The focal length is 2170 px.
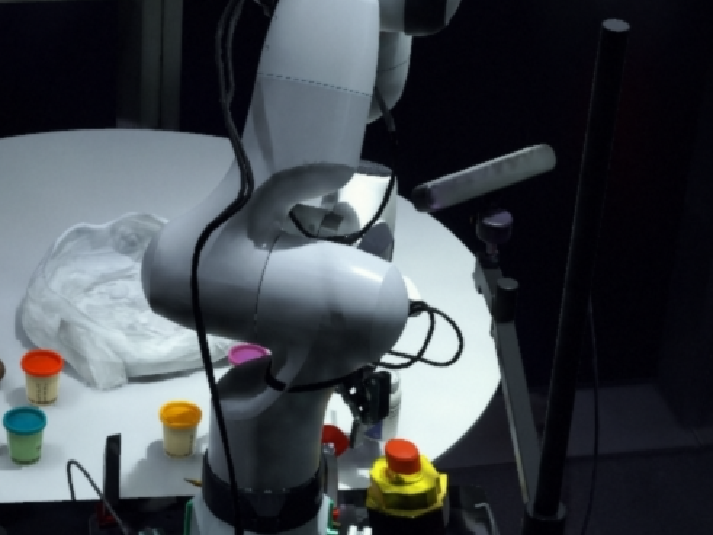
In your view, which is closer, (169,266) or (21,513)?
(169,266)

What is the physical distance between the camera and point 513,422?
6.898 ft

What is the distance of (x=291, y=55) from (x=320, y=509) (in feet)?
1.51

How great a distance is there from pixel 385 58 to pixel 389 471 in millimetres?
446

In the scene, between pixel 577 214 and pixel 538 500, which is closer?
pixel 577 214

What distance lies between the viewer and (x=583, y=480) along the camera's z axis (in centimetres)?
385.8

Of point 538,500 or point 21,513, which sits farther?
point 21,513

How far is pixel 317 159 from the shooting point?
198.3cm

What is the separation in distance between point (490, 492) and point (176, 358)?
1219 mm

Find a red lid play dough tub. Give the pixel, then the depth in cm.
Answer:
(45, 385), 264.3 cm

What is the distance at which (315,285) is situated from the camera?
6.483 ft

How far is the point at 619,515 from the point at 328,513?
5.496 ft

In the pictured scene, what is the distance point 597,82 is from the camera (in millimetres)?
1731

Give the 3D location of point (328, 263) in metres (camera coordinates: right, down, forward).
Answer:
(-0.025, -0.003, 1.985)

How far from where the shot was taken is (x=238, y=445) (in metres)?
2.07

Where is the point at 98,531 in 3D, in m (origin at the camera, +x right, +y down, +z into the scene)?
(-0.275, 0.280, 2.308)

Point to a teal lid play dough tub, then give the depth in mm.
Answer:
(29, 444), 2537 mm

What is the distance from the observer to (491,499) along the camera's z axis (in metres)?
3.79

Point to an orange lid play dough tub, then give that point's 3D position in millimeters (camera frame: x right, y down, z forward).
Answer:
[186, 442], at (-202, 208, 2574)

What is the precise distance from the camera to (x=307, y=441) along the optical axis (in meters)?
2.08

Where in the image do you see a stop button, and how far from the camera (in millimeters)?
(398, 518), 2304 millimeters
